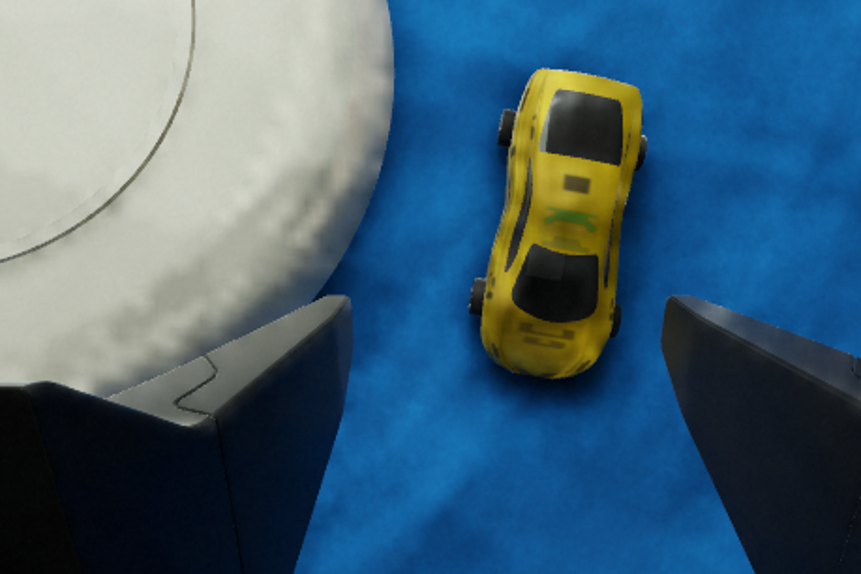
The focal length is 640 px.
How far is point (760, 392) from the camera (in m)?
0.08
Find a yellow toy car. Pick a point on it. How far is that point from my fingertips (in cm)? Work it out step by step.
Where the fingertips would meet: pixel (507, 324), depth ≈ 11.5 cm
Yellow toy car: pixel (556, 331), depth ≈ 15.7 cm
Ahead = object depth - fingertip depth = 15.7 - 11.5 = 4.2 cm
Right of the fingertips ≈ 1.5 cm
Down from the fingertips ≈ 0.5 cm
Straight-line distance = sqrt(ahead^2 + right^2 + down^2) = sqrt(4.2^2 + 1.5^2 + 0.5^2) = 4.5 cm
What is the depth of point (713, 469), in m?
0.10
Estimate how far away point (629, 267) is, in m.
0.17
